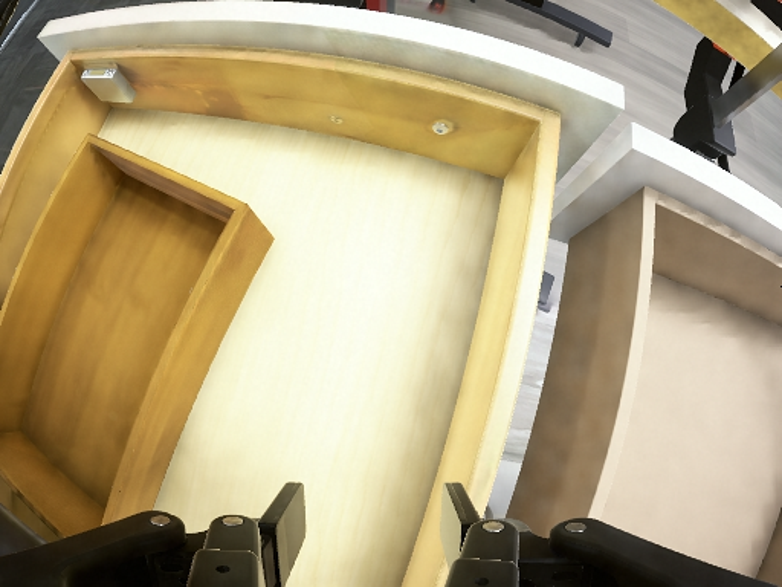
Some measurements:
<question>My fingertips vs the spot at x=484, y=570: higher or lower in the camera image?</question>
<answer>Higher.</answer>
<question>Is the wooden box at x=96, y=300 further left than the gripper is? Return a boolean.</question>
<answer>True</answer>
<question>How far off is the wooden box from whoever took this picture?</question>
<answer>245 millimetres.</answer>
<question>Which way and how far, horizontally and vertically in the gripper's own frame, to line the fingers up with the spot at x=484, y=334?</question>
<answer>Right 60 millimetres, up 63 millimetres.</answer>
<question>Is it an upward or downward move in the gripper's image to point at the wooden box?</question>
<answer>Up.</answer>
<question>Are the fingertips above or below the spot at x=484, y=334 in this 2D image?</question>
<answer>Below.</answer>
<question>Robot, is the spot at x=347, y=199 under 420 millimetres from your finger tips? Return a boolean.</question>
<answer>True</answer>
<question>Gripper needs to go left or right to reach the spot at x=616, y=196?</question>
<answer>Right.</answer>
